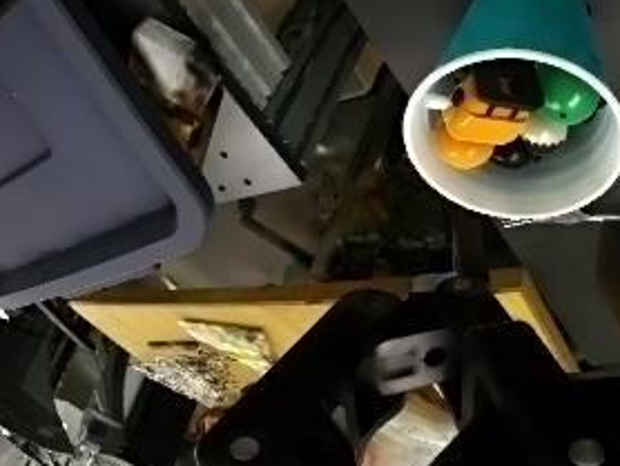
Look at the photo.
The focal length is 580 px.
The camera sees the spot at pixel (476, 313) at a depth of 11.1 centimetres.
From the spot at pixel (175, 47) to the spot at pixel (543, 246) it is 33.1 centimetres.
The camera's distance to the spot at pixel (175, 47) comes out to 27.8 centimetres.
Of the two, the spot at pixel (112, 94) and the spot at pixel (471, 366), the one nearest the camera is the spot at pixel (471, 366).
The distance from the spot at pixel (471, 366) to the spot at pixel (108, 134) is 25.7 centimetres.
